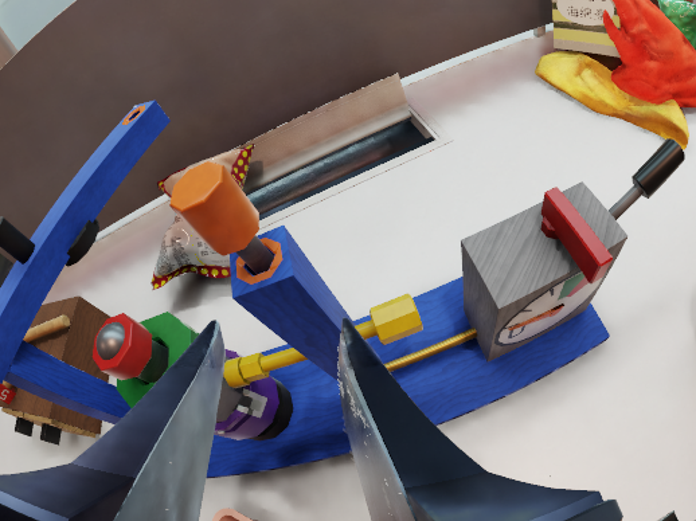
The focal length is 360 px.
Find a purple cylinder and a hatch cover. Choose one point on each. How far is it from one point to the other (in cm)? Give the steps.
Purple cylinder: at (255, 420), depth ≈ 22.7 cm
Hatch cover: at (325, 128), depth ≈ 49.7 cm
Gap in the image plane ≈ 27.3 cm
Depth gap = 49.7 − 22.7 = 27.0 cm
Straight-line distance = √(gap in the image plane² + depth gap²) = √(27.3² + 27.0²) = 38.4 cm
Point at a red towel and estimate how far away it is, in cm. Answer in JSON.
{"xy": [655, 75], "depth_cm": 29.2}
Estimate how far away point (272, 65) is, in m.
0.454
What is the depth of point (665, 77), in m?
0.283
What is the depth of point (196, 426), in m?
0.074
